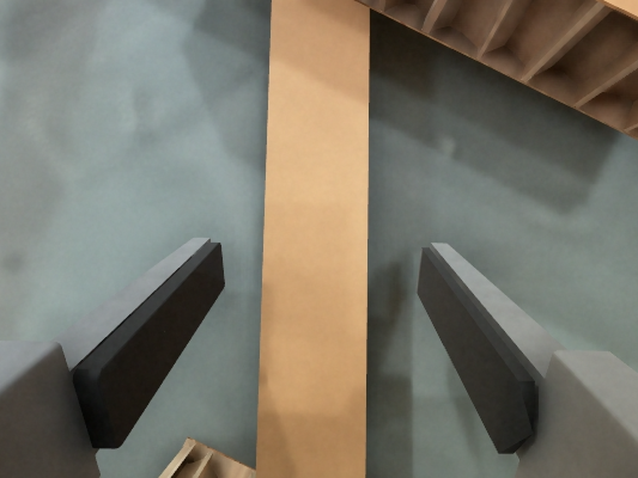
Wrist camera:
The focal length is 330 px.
Question: From the camera, how far is the surface at (49, 294)? Answer in cm. No need to be exact.
Answer: The camera is 11 centimetres from the surface at (49, 294).

Question: camera distance: the surface at (352, 230) less than the surface at (619, 264)?
Answer: Yes

Question: how far away is the surface at (269, 169) from the camera in this shot
Answer in cm. No need to be exact.
Answer: Approximately 8 centimetres.

